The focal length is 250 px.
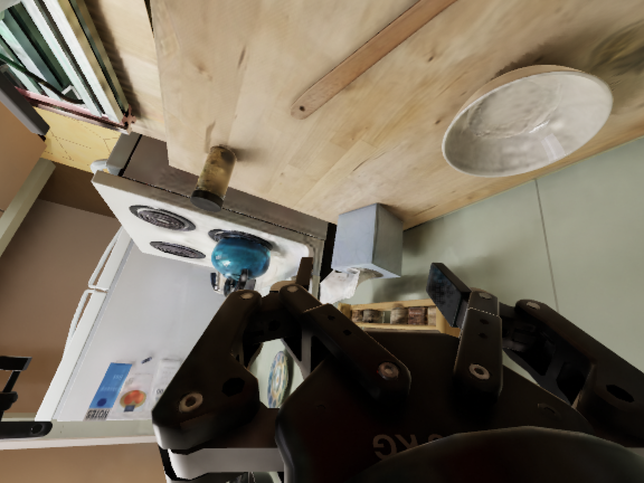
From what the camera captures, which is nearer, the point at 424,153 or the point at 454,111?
the point at 454,111

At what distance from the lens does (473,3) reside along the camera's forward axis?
0.206 meters

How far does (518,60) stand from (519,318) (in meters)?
0.270

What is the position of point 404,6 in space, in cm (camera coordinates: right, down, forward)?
(7.3, -20.4, 21.7)

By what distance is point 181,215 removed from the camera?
757 mm

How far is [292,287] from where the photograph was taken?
0.375 feet

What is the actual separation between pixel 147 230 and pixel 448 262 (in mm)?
996

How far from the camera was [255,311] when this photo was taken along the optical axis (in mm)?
104

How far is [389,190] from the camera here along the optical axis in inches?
18.96

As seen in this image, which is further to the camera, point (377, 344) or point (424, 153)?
point (424, 153)

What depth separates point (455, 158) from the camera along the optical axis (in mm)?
314

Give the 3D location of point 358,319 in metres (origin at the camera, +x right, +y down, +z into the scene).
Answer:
(0.092, 0.188, 0.609)

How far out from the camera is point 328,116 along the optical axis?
343mm

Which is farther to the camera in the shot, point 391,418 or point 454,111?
point 454,111

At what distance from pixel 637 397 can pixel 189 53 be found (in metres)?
0.414

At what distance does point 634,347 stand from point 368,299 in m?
0.499

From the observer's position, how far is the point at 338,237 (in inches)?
22.84
